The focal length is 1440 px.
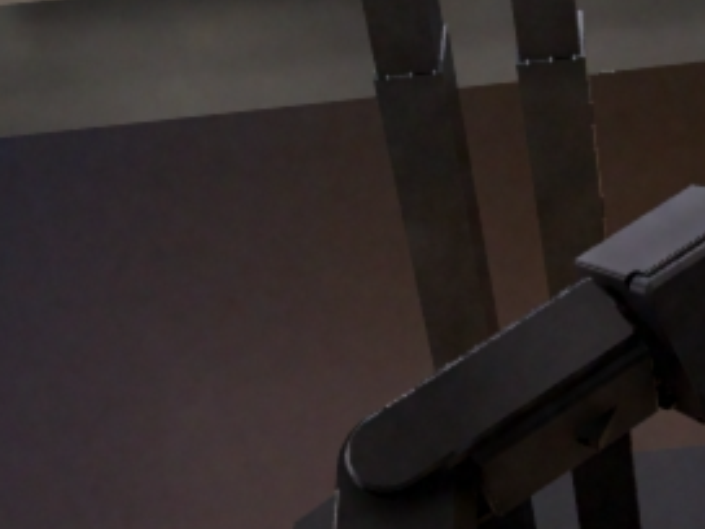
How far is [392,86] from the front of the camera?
96.7 centimetres

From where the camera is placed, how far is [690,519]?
4.728ft

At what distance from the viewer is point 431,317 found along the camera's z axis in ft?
3.493

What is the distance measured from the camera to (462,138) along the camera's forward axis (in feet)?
3.409

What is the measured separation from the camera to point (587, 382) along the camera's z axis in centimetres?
67.4

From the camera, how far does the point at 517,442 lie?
2.190 feet

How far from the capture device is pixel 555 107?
3.156 ft
